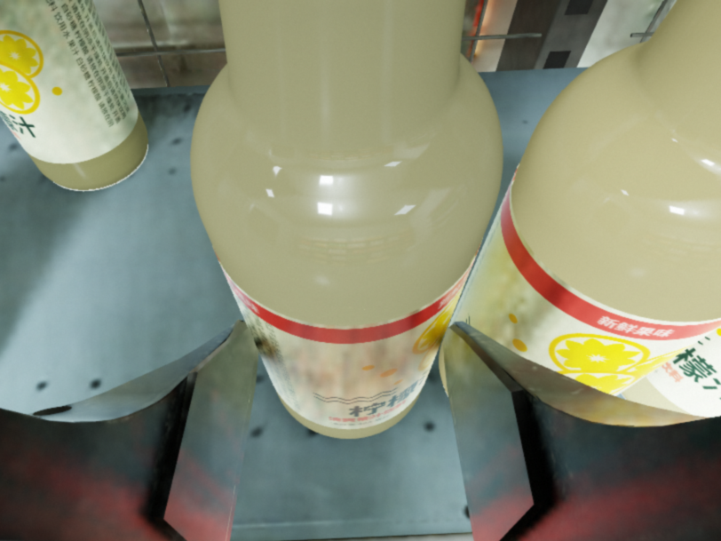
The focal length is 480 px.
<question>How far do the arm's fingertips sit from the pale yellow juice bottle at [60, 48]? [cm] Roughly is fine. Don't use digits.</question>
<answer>eighteen centimetres</answer>
